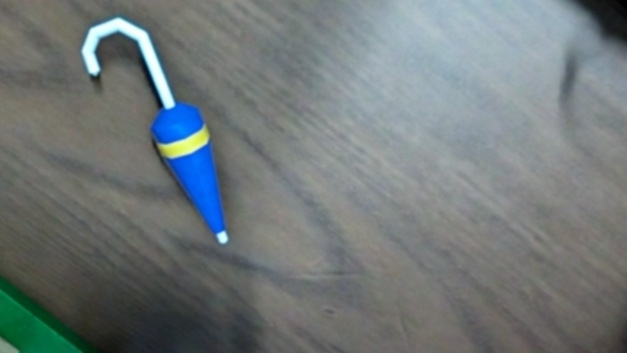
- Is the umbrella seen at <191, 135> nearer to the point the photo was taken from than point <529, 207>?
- Yes
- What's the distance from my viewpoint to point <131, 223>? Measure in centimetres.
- Close to 22.0 cm.
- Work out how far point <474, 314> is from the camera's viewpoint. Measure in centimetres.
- About 25.0 cm from the camera.
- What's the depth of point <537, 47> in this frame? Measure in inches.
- Approximately 8.2 in.
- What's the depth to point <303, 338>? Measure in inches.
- I'd say 9.8 in.
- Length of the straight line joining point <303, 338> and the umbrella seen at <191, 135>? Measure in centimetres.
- approx 14.4 cm
